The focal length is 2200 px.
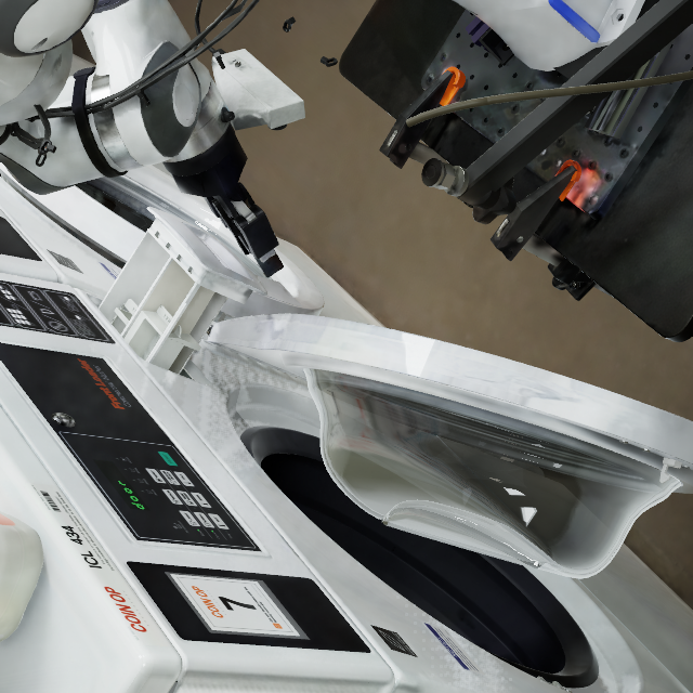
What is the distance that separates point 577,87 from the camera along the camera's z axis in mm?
1429

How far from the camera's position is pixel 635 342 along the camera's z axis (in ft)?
9.571

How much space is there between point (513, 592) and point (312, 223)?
1121 millimetres

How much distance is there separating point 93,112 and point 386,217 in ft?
4.625

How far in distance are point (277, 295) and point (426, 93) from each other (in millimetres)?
529

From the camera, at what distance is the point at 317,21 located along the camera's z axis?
358.3 centimetres

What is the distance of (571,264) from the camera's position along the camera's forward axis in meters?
2.063

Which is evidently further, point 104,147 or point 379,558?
point 379,558

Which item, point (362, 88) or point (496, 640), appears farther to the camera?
point (496, 640)

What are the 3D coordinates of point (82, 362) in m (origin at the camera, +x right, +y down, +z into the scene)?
(-0.255, 0.015, 2.123)

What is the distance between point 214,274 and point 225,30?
346mm

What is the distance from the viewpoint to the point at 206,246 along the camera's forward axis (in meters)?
2.251

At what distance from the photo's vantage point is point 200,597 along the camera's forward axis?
1.789 metres

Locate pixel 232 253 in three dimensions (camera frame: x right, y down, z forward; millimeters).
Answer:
(-119, -97, 2299)

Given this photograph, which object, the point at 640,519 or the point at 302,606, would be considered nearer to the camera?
the point at 302,606

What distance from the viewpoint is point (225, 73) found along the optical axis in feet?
7.050

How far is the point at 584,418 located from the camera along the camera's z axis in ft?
6.593
